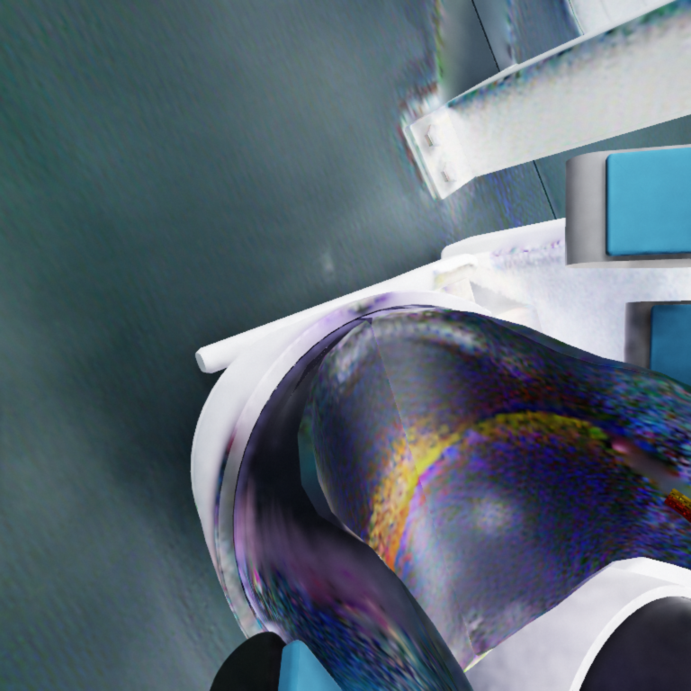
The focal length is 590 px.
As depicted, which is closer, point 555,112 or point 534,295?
point 534,295

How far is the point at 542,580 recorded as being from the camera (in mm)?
168

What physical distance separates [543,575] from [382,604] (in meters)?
0.093

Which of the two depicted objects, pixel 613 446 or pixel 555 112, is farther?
pixel 555 112

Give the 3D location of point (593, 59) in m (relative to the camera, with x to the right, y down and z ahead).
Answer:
(0.102, -0.118, 0.245)

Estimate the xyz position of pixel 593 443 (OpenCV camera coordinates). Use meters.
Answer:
(0.062, 0.024, 0.149)

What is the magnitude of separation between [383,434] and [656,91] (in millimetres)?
187

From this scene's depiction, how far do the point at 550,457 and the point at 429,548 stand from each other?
0.040 m

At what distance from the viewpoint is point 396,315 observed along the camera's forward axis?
151 mm

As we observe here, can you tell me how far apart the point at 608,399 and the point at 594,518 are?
0.036 meters

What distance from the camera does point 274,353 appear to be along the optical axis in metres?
0.149

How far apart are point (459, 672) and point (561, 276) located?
6.91 inches

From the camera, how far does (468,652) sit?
0.167m

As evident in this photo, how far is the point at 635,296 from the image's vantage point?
20.4 centimetres

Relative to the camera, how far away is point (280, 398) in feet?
0.456

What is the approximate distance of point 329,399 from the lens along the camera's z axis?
0.137 meters

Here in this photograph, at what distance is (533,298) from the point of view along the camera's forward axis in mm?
246

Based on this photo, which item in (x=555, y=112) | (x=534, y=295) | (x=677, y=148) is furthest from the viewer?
(x=555, y=112)

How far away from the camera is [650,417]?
0.134 metres

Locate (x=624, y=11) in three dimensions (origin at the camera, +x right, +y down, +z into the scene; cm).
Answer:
(17.2, -20.6, 36.7)

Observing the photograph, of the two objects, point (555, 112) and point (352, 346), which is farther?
point (555, 112)

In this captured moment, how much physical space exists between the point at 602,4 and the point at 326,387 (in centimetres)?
36.3

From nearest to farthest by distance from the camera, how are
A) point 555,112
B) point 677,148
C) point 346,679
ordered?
point 346,679 → point 677,148 → point 555,112
